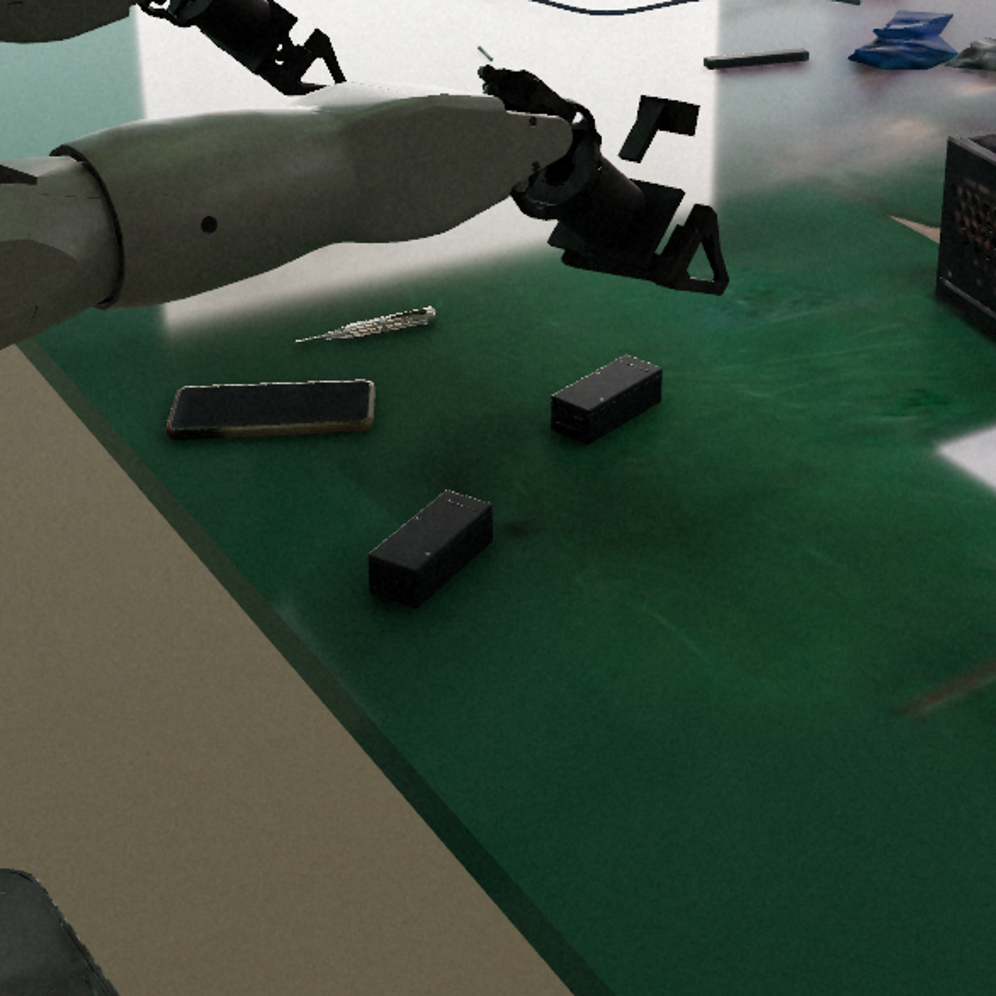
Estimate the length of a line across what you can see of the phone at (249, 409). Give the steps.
Real size ≈ 16.9 cm
Opposite edges: (170, 413), (373, 405)
Size in the image = sqrt((373 - 170)^2 + (413 - 405)^2) = 203 px
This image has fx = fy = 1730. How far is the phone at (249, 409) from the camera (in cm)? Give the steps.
Distance from the camera = focal length * real size / size in the image = 1730 * 16.9 / 203 = 144.0 cm
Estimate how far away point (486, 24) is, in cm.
257.9
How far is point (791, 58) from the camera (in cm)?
246.1
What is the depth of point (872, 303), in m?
1.74
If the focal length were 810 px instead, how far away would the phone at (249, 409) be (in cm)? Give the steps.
Distance from the camera = focal length * real size / size in the image = 810 * 16.9 / 203 = 67.4 cm
